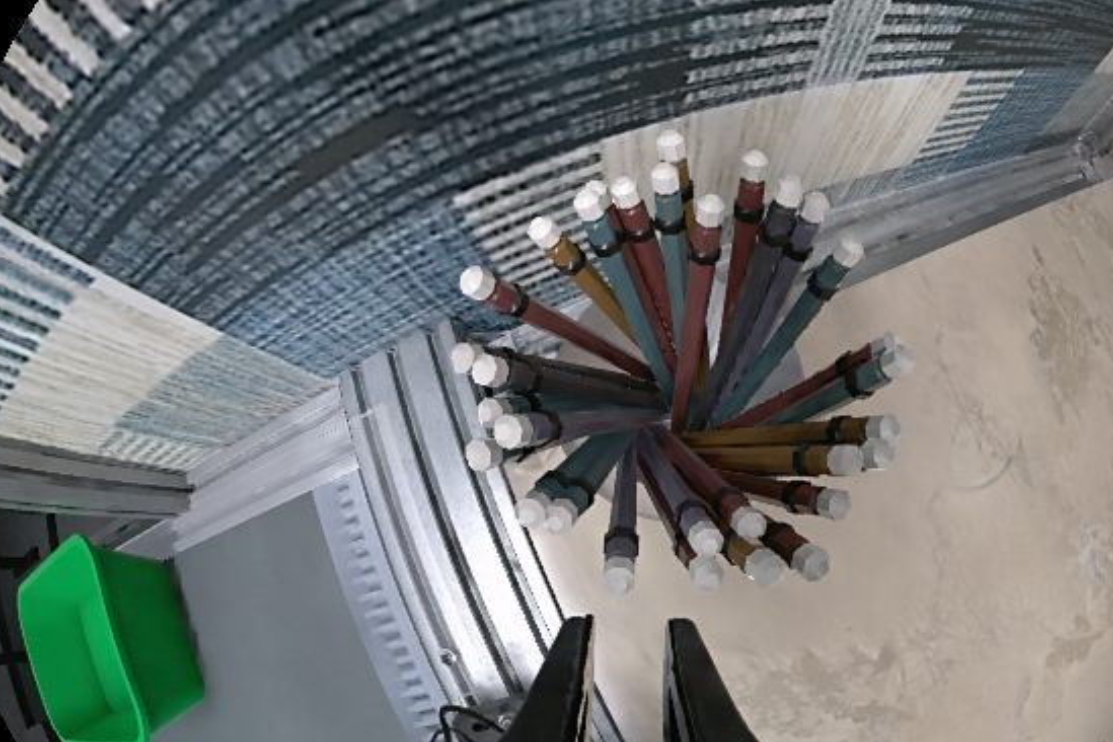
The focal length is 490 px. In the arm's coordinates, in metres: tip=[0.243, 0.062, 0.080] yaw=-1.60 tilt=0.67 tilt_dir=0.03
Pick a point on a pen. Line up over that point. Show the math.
Pen: pixel (619, 542)
Spot straight below the gripper: (640, 549)
Offset right in the image: about -0.003 m
Offset up in the image: about 0.021 m
Image right, in the arm's axes = (cos(yaw), sin(yaw)) = (cos(-1.60), sin(-1.60)) = (-0.029, -1.000)
Image up, in the arm's axes = (-sin(yaw), cos(yaw)) = (1.000, -0.029)
Move = offset right * image right + offset up * image up = -0.003 * (-0.029, -1.000) + 0.021 * (1.000, -0.029) = (0.021, 0.002) m
New position = tip + move = (0.243, 0.062) + (0.021, 0.002) = (0.264, 0.064) m
Length of the move = sqrt(0.021^2 + 0.002^2) = 0.021 m
Lined up before the move (within 0.02 m)? 0.021 >= 0.02, so no
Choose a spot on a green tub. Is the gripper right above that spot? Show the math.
Green tub: pixel (155, 665)
Spot straight below the gripper: (640, 549)
Offset right in the image: about -0.353 m
Offset up in the image: about -0.132 m
Image right, in the arm's axes = (cos(yaw), sin(yaw)) = (cos(-1.60), sin(-1.60)) = (-0.029, -1.000)
Image up, in the arm's axes = (-sin(yaw), cos(yaw)) = (1.000, -0.029)
Move = offset right * image right + offset up * image up = -0.353 * (-0.029, -1.000) + (-0.132) * (1.000, -0.029) = (-0.122, 0.357) m
New position = tip + move = (0.243, 0.062) + (-0.122, 0.357) = (0.121, 0.419) m
Length of the move = sqrt((-0.122)^2 + 0.357^2) = 0.377 m
Lined up (within 0.02 m)? 0.377 >= 0.02, so no
